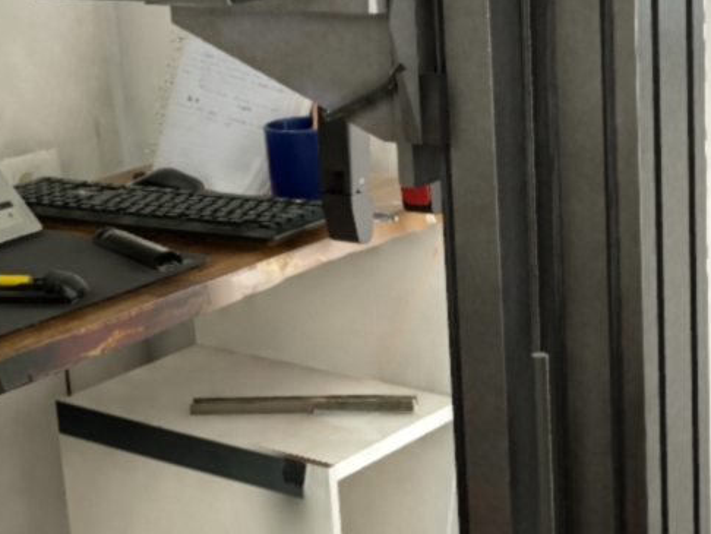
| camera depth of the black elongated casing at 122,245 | 1.68 metres |
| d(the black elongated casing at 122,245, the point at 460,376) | 0.70 metres |
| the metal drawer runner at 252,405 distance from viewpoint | 1.94 metres |
